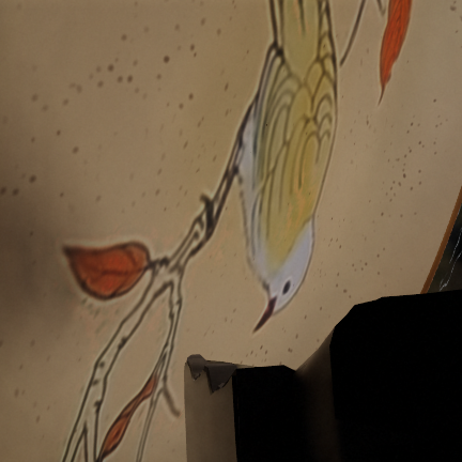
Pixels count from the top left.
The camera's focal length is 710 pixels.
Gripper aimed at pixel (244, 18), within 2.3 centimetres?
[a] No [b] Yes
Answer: [a]
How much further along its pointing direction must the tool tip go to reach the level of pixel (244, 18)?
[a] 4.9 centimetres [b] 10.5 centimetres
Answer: [a]
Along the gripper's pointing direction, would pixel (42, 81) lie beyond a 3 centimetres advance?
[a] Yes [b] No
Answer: [b]
